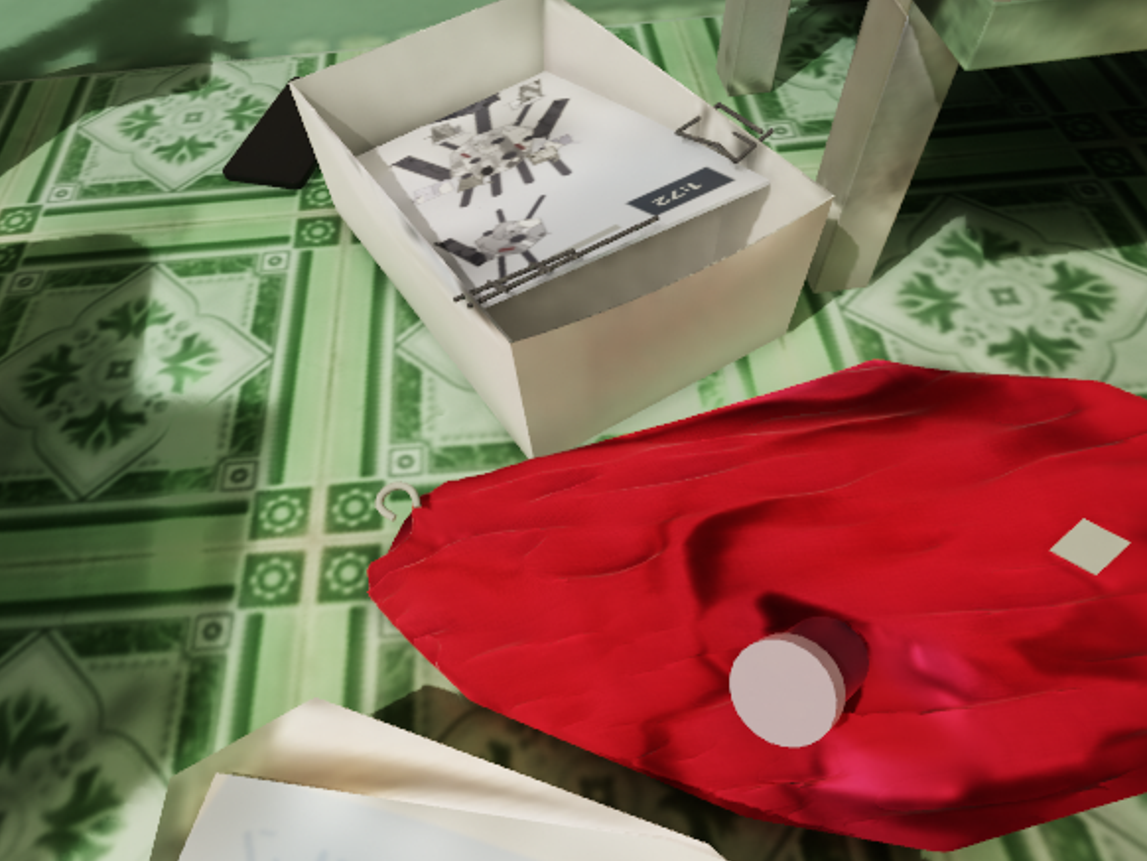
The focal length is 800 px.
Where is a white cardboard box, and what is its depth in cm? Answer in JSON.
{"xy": [686, 339], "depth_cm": 48.6}
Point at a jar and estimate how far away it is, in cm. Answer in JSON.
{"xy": [787, 666], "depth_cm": 34.2}
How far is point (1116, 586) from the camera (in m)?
0.408
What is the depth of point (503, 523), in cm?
44.0
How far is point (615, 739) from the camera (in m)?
0.386
